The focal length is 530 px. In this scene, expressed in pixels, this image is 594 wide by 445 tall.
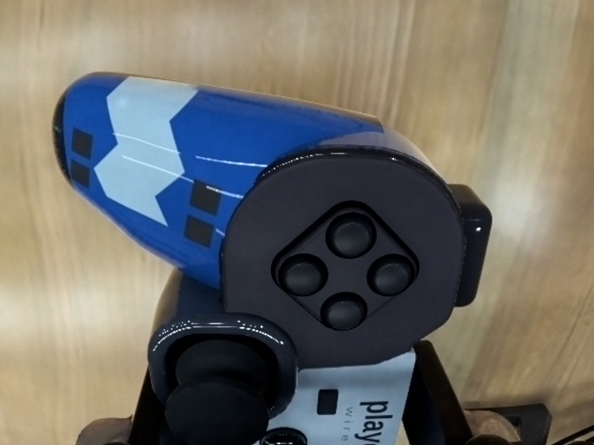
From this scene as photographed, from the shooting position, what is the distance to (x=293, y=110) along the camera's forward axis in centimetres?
9.4

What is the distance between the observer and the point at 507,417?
217 mm

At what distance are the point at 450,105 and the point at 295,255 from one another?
0.332 feet

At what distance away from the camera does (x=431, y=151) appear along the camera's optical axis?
17.3cm

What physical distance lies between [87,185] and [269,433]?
0.067 meters

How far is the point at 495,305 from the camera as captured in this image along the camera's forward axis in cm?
19.9

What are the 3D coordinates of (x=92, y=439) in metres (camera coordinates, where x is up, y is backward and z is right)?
(-0.046, -0.100, -0.043)

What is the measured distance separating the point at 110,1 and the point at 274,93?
6.0cm

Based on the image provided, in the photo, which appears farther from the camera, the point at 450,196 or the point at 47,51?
the point at 47,51

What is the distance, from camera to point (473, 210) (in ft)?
0.313

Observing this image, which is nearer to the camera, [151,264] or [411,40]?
[411,40]

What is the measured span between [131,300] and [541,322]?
0.166 meters

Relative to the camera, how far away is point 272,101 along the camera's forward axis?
0.095 meters

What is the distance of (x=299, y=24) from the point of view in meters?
0.155

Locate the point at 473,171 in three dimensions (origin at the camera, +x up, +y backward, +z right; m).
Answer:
(0.017, -0.176, 0.061)

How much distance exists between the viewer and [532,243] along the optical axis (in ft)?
0.618

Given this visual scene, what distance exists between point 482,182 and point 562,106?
0.040 metres

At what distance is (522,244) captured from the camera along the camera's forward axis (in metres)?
0.188

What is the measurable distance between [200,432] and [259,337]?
0.021 m

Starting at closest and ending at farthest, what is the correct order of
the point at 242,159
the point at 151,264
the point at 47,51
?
the point at 242,159 < the point at 47,51 < the point at 151,264

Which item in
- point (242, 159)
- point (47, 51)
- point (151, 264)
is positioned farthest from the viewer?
point (151, 264)

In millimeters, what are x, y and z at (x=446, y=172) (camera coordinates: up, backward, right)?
(17, -176, 51)

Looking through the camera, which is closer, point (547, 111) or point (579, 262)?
point (547, 111)
